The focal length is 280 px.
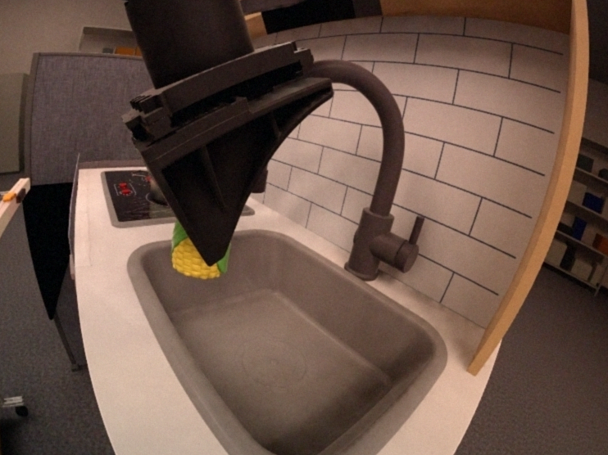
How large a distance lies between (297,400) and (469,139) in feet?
0.868

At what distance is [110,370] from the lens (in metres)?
0.108

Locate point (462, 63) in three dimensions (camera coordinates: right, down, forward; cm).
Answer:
(14.9, -15.3, 19.9)

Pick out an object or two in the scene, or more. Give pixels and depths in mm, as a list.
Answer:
- tap lever [404,260]: 229 mm

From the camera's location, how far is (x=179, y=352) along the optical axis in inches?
5.14

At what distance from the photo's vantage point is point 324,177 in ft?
1.111

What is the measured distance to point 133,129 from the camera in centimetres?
10.8

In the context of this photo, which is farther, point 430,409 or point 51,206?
point 51,206

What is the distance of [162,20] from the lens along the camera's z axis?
8.4 centimetres

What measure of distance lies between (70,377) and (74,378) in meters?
0.016

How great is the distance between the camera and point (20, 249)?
982 millimetres

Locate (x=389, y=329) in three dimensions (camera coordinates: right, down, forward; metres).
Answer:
(0.074, 0.088, 0.221)

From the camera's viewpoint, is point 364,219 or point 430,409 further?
point 364,219

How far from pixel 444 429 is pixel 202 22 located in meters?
0.236

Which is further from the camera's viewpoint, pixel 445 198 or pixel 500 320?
pixel 445 198

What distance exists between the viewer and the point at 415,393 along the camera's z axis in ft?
0.434

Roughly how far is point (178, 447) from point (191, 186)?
12.2 centimetres

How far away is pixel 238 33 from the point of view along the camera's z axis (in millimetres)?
105
